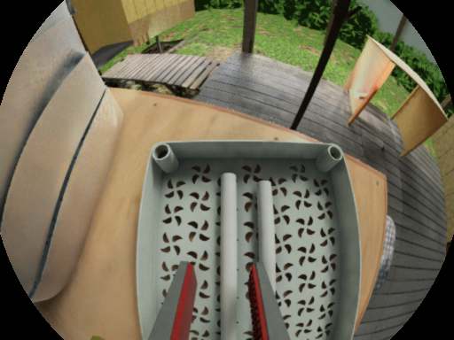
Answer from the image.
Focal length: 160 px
Q1. How far forward is the white shelf panel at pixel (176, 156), measured from the fingertips along where the gripper points? No need to be exact.
A1. ~8 cm.

Q2. How far is the white tube at pixel (230, 209) from the end effector fingertips? No need to be exact.
A2. ~5 cm.

Q3. left or right for the spot at pixel (309, 144)
A3. Right.

Q4. To get the white shelf panel straight ahead of the gripper, up or down in its camera view?
A4. Up.

Q5. How would you describe where the spot at pixel (217, 164) is, relative to the fingers, on all three gripper axes? No need to be exact.
A5. 1 cm to the left, then 5 cm up, then 8 cm forward.

Q6. The white shelf panel left of the gripper?
A6. Yes.

Q7. Sideways and up-down adjustment to point the claw at the spot at pixel (242, 283)? No need to be exact.
A7. 1 cm to the right, then 3 cm down.

